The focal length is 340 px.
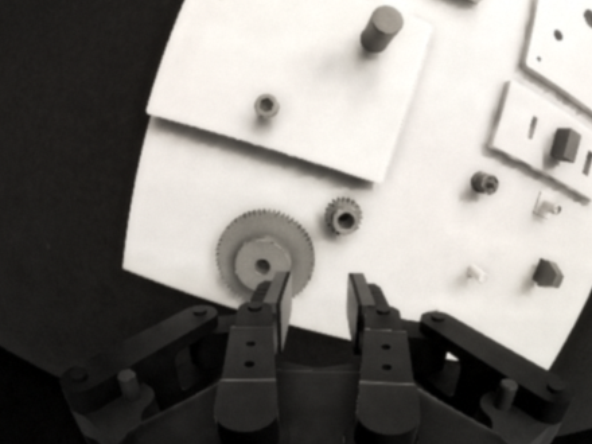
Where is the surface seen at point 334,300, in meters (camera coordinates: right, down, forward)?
(0.026, 0.054, 0.223)

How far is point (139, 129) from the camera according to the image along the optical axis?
208 mm

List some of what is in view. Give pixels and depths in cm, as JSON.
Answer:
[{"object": "small grey gear", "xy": [337, 210], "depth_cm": 19.0}, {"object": "gray angular block", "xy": [552, 276], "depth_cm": 19.1}, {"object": "dark gray cylinder", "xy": [385, 18], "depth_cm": 13.6}, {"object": "large gray gear", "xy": [256, 236], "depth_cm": 20.5}]

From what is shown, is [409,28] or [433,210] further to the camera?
[433,210]

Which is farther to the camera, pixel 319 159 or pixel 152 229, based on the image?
pixel 152 229

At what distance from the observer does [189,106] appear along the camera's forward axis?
0.184m

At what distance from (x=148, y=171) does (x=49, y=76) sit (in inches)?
5.05

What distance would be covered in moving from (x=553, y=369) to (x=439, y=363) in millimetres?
272

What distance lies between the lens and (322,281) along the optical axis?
22.0 centimetres

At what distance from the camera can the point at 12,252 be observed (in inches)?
9.29

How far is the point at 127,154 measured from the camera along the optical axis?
0.697 ft

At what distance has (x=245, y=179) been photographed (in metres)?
0.207

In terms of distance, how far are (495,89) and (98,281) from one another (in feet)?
1.068

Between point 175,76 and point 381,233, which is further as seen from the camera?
point 381,233

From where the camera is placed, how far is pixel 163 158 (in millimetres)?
205

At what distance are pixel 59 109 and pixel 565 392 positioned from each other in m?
0.317

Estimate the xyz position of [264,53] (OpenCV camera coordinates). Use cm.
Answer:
(-2.0, -9.6, 17.6)

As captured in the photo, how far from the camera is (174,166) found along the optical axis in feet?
0.677
